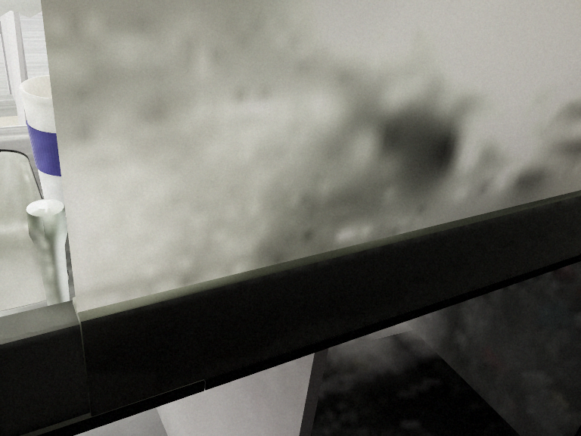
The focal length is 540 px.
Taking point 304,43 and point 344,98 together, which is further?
point 344,98

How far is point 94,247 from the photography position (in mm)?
383

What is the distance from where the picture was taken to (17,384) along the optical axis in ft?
1.32

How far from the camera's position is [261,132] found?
0.40m

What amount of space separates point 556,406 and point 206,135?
1.26m

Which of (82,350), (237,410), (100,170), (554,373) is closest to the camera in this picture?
(100,170)

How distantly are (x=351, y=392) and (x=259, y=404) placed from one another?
2.583 feet

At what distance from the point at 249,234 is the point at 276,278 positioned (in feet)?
0.17

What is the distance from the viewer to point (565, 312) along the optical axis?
1.24m

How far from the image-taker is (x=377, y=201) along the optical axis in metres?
0.51

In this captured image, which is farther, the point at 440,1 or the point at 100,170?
the point at 440,1

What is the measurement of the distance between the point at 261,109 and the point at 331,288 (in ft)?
0.67

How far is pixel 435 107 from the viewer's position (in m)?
0.48

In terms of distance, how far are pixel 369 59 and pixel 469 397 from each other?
4.337 feet

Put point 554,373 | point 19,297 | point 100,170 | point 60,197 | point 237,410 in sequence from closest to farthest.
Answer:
point 100,170, point 60,197, point 19,297, point 237,410, point 554,373

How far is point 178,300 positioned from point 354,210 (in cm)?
17.7

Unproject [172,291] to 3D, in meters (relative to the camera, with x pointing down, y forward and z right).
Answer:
(0.058, 0.437, -0.095)

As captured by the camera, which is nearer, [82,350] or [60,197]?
[82,350]

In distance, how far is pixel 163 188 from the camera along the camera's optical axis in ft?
1.27

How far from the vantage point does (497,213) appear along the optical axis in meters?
0.61

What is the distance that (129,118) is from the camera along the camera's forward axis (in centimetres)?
34.9

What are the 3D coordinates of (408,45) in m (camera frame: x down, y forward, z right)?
(-0.137, 0.433, 0.093)

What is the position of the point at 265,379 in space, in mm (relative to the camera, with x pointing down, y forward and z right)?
(211, 712, -33)
